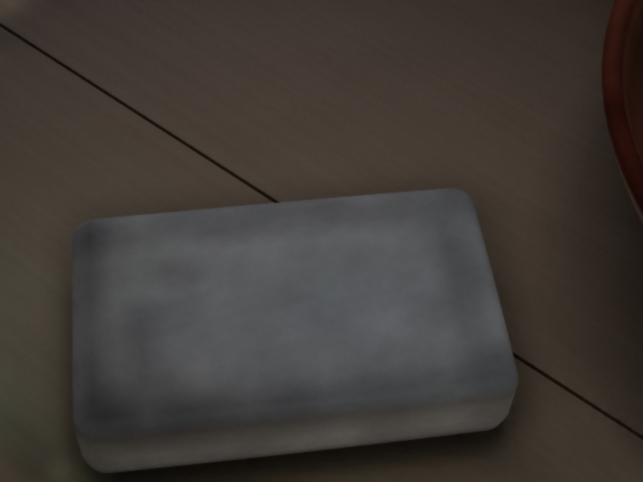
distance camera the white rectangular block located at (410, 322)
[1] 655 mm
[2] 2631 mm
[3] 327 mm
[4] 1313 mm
3

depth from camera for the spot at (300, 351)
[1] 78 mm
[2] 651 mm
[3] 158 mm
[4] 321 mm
4

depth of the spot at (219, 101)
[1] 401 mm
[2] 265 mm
1

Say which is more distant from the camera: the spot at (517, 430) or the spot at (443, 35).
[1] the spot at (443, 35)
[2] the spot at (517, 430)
1

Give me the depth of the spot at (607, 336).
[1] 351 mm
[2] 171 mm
1

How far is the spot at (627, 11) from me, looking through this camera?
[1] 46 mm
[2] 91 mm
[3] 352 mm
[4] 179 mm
3

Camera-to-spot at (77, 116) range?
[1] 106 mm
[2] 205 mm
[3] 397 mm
3

